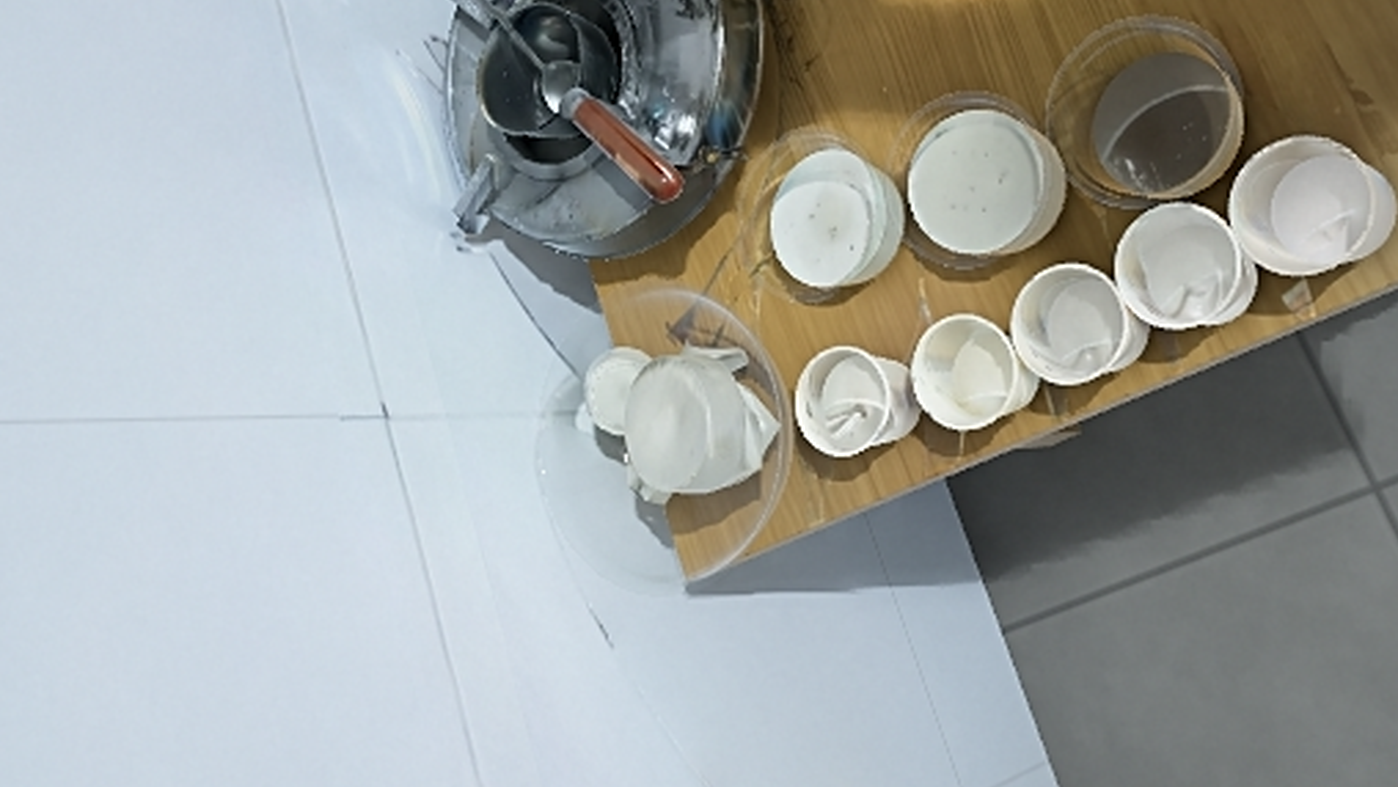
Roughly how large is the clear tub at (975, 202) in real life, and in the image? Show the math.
Physical span: about 10.3 cm
Opposite edges: (889, 219), (1048, 140)
Apparent span = sqrt((1048 - 889)^2 + (219 - 140)^2) = 178 px
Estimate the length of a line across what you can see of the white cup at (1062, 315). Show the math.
Physical span: about 6.5 cm
Opposite edges: (1032, 280), (1110, 371)
Apparent span = sqrt((1110 - 1032)^2 + (371 - 280)^2) = 120 px
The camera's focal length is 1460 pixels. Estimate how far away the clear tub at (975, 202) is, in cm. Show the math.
Depth = focal length * physical span / apparent span = 1460 * 10.3 / 178 = 84.5 cm
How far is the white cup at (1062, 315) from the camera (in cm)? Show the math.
Depth = focal length * physical span / apparent span = 1460 * 6.5 / 120 = 79.1 cm
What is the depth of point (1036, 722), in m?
1.340
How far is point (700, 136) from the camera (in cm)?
89.5
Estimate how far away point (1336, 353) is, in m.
1.197
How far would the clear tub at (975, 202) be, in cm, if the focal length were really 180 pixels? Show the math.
Depth = focal length * physical span / apparent span = 180 * 10.3 / 178 = 10.4 cm
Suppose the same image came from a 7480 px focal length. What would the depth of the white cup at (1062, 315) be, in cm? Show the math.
Depth = focal length * physical span / apparent span = 7480 * 6.5 / 120 = 405.2 cm
